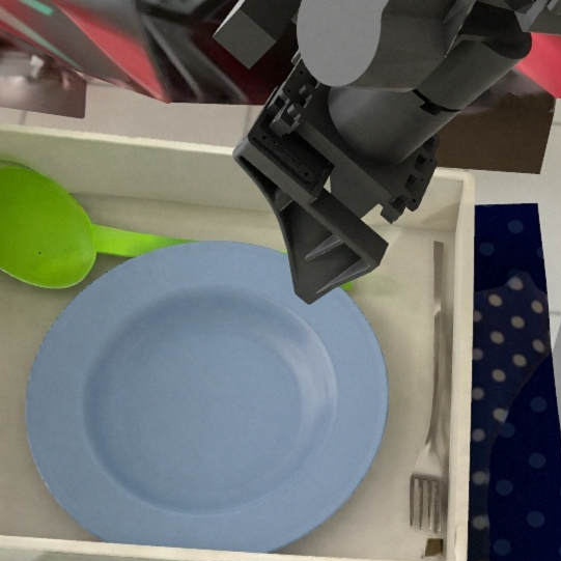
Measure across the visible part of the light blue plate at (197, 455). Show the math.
Physical size: about 26.2 cm
Edges: (28, 382), (388, 406)
Size in pixels = sqrt((388 - 28)^2 + (406 - 382)^2) = 361 px
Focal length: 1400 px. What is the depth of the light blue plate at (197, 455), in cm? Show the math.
Depth = focal length * physical size / size in pixels = 1400 * 26.2 / 361 = 101.6 cm
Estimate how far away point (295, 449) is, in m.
1.025
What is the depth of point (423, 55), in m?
0.672
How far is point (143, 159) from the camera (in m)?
1.088
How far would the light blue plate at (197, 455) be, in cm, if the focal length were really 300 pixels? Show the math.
Depth = focal length * physical size / size in pixels = 300 * 26.2 / 361 = 21.8 cm
